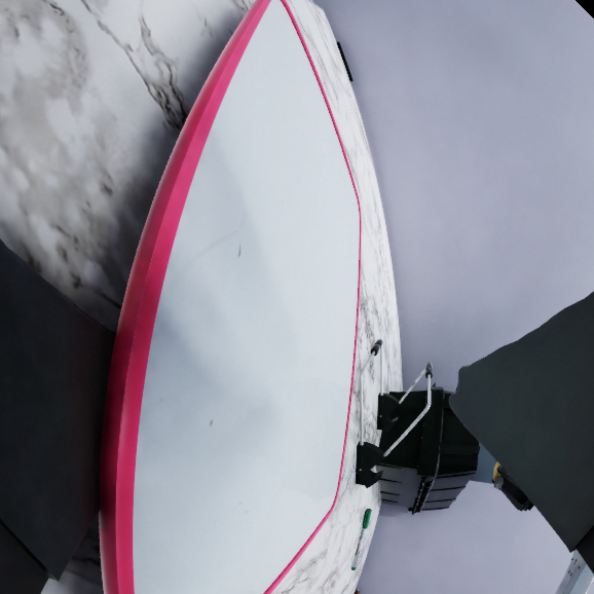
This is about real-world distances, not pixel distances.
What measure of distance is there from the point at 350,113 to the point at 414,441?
58.8 centimetres

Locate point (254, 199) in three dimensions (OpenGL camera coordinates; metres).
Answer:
(-0.014, 0.034, -0.101)

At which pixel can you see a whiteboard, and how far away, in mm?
[280,227], 123 mm

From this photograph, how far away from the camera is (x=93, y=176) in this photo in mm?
70

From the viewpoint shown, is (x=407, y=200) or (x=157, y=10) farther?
(x=407, y=200)

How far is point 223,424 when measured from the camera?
0.081m

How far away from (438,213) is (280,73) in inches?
21.61

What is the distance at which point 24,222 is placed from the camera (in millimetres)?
51

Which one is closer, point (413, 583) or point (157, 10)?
point (157, 10)

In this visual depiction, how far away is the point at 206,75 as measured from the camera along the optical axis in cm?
11.3

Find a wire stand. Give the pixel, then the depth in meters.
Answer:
(369, 452), 0.348 meters

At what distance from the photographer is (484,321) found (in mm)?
716

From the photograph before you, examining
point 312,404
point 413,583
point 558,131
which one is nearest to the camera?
point 312,404

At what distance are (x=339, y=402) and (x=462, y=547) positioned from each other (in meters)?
0.823

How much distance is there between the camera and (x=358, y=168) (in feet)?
1.316

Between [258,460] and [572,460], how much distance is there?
102 mm

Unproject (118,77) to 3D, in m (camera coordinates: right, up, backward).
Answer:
(-0.059, 0.078, -0.072)

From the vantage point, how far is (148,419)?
2.13 inches

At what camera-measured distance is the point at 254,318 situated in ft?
0.332
